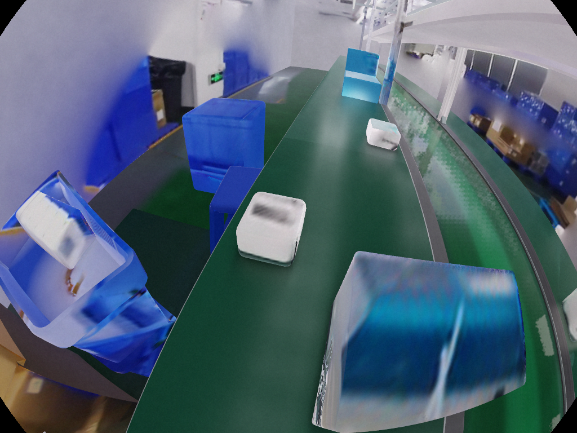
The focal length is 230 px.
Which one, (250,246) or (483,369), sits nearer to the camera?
(483,369)

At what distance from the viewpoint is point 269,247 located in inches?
11.88

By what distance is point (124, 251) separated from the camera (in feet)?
1.296

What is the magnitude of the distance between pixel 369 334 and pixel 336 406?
0.198 ft

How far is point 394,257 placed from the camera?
0.210 meters

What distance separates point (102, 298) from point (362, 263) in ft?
1.508

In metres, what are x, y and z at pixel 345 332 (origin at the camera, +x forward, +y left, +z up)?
(0.169, -0.046, -0.094)

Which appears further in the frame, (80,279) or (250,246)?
(80,279)

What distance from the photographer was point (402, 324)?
161mm

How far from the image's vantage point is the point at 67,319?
0.265 metres

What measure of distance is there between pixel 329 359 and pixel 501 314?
0.194m

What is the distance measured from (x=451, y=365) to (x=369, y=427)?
3.41 inches

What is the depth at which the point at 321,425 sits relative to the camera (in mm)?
141

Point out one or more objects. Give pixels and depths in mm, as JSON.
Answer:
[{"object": "white rounded cube", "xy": [257, 239], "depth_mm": 297}]

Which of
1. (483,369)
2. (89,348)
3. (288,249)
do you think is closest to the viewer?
(483,369)

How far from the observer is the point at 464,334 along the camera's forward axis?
0.150 m

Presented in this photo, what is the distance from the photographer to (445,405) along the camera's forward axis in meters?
0.108

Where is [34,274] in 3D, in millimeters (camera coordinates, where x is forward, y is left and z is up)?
(385, 761, -173)
